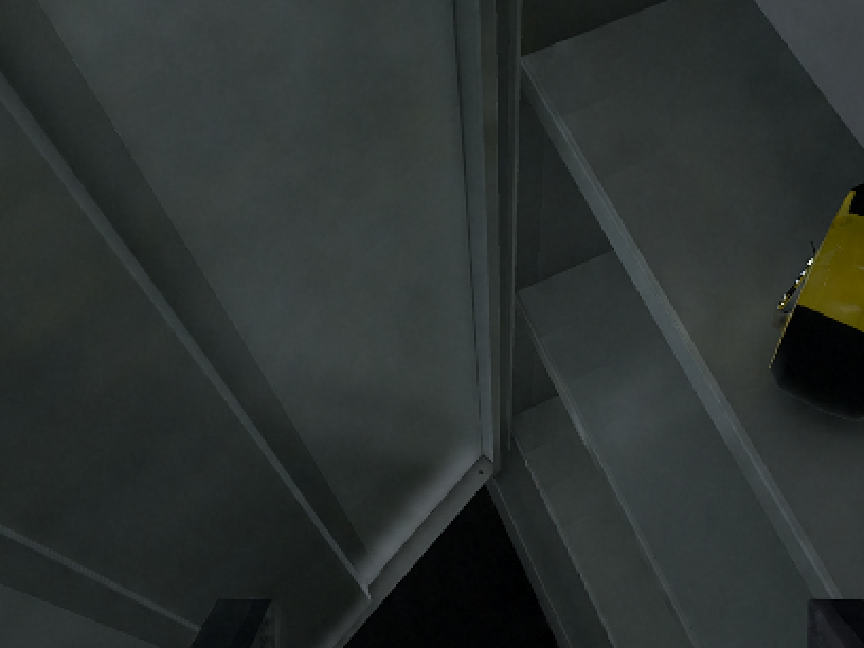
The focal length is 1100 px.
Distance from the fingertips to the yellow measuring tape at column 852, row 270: 287 millimetres.
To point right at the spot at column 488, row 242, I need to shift 6 millimetres left and 8 millimetres up.
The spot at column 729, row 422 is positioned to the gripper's right.
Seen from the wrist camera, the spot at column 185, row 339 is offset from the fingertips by 123 millimetres left.
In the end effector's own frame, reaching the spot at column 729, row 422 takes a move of 97 millimetres right, 54 millimetres down and 310 millimetres forward.
